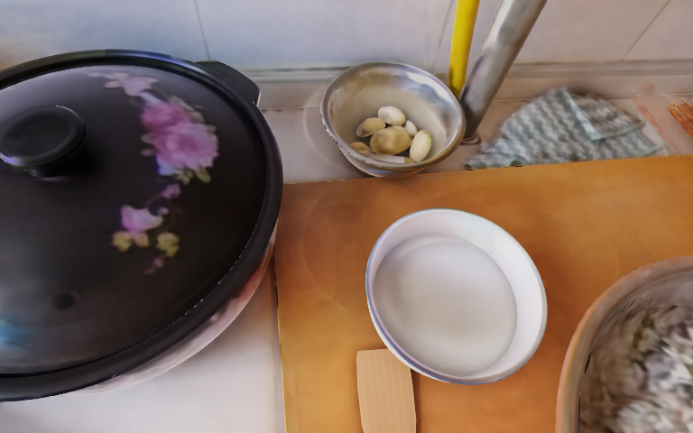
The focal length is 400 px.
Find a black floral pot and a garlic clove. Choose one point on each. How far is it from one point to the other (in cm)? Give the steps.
Black floral pot: pixel (200, 322), depth ≈ 23.7 cm
Garlic clove: pixel (374, 127), depth ≈ 45.6 cm
Difference across the image ≈ 20.4 cm
Depth difference = 45.6 − 23.7 = 21.9 cm
Total distance = √(difference across the image² + depth difference²) = √(20.4² + 21.9²) = 29.9 cm
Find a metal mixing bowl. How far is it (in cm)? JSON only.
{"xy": [672, 288], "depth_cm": 30.5}
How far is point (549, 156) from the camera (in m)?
0.468
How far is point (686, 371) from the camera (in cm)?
28.7
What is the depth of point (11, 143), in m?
0.231
